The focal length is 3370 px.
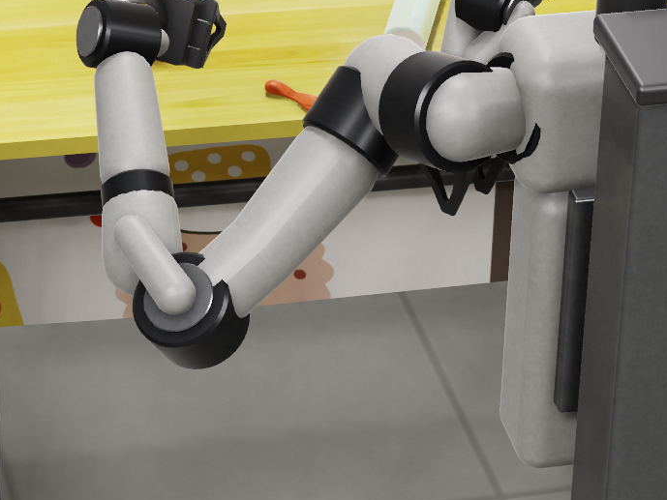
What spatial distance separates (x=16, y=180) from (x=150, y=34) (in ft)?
3.438

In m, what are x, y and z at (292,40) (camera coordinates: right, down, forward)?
(-0.045, -0.231, 3.707)

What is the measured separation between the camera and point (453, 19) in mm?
3062

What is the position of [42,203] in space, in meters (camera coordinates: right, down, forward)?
(-0.345, -0.055, 3.994)

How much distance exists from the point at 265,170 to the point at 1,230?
0.328 m

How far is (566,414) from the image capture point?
2982 millimetres

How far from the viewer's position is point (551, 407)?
2974 mm

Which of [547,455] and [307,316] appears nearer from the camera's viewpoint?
[547,455]

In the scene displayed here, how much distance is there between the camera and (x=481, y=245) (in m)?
4.232

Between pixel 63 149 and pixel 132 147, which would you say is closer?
pixel 132 147

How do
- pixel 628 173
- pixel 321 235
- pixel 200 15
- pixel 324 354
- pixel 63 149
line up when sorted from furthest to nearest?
pixel 324 354 > pixel 63 149 > pixel 200 15 > pixel 321 235 > pixel 628 173

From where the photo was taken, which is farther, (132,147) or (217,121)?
(217,121)

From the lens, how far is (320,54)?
3.680 m

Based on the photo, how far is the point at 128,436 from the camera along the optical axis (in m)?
4.339

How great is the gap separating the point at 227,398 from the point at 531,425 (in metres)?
1.466

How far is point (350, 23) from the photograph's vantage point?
374.3 centimetres

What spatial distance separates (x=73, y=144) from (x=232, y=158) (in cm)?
58.5

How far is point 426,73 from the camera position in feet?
9.248

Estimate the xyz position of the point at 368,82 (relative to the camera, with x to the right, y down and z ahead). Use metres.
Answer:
(0.030, -0.143, 2.890)

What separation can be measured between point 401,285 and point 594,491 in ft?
4.439

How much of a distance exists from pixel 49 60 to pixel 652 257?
3.582ft

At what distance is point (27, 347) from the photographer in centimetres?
450.8

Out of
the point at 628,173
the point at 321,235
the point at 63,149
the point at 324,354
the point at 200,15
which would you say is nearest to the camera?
the point at 628,173
